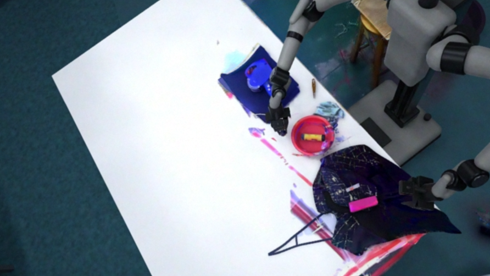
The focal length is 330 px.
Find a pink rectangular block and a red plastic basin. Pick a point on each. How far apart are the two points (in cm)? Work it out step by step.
Pink rectangular block: pixel (358, 206), depth ≈ 129.9 cm
Red plastic basin: pixel (310, 125), depth ≈ 148.2 cm
Difference across the image ≈ 36.7 cm
Depth difference = 148.2 - 129.9 = 18.3 cm
Straight-line distance = √(difference across the image² + depth difference²) = √(36.7² + 18.3²) = 41.0 cm
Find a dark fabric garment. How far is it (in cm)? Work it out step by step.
Position in the image: (355, 164)
Opposite edges: (344, 148), (365, 248)
Span in pixels = √((365 - 344)² + (248 - 148)²) = 102 px
True span ≈ 40.8 cm
Distance from the camera = focal length · true span / span in pixels = 330 · 40.8 / 102 = 132.0 cm
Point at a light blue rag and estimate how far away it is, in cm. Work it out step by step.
Position in the image: (328, 108)
Opposite edges: (318, 107), (343, 116)
Span in pixels = √((343 - 318)² + (116 - 107)²) = 27 px
True span ≈ 11.8 cm
Distance from the camera = focal length · true span / span in pixels = 330 · 11.8 / 27 = 144.2 cm
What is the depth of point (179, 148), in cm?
156.6
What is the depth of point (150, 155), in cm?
158.1
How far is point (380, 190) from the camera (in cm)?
133.2
